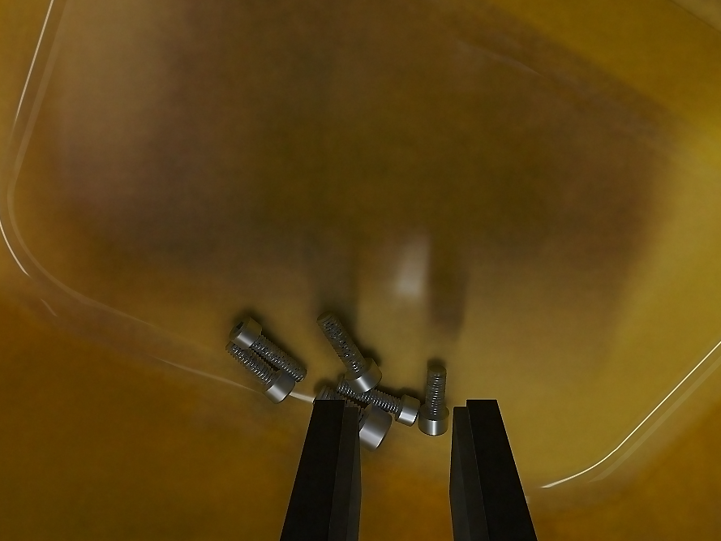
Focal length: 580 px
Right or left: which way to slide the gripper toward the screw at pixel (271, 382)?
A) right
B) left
B
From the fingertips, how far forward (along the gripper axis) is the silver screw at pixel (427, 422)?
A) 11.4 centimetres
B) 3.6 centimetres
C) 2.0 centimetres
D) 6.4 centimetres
B
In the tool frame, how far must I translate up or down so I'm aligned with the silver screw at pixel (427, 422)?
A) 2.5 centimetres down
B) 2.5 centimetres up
A
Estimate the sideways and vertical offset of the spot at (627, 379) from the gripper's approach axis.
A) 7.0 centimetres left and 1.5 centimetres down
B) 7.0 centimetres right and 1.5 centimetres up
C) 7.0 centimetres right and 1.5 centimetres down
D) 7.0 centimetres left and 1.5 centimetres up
C
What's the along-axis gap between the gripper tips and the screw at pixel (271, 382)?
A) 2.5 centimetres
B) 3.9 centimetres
B
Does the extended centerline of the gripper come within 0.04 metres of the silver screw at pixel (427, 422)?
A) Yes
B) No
A
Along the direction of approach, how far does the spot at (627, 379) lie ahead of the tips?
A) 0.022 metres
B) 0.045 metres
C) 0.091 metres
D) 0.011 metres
B
